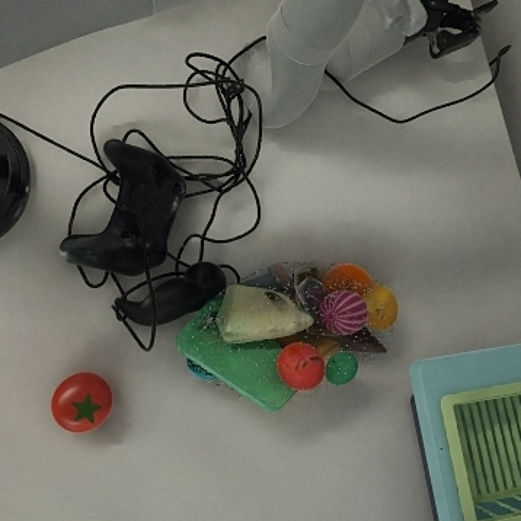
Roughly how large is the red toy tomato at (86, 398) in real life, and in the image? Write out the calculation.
Actual size ≈ 6.1 cm
Edge pixels: (59, 425), (105, 380)
Apparent size = √((105 − 59)² + (425 − 380)²) = 64 px
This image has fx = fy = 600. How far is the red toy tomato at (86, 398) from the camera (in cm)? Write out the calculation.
Distance = focal length × actual size / apparent size = 600 × 6.1 / 64 = 57.2 cm
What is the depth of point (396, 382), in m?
0.690
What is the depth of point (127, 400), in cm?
64.1
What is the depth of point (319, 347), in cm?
64.1
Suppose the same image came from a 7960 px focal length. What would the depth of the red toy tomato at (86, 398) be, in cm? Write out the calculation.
Distance = focal length × actual size / apparent size = 7960 × 6.1 / 64 = 758.7 cm
